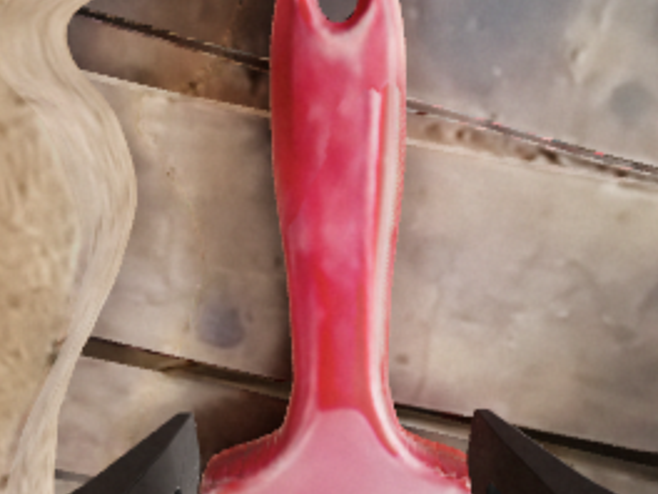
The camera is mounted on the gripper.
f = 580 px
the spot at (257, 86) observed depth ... 5.1 inches
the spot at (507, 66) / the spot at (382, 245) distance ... 1.8 inches
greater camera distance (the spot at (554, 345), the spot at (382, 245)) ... The spot at (554, 345)
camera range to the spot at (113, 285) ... 5.4 inches
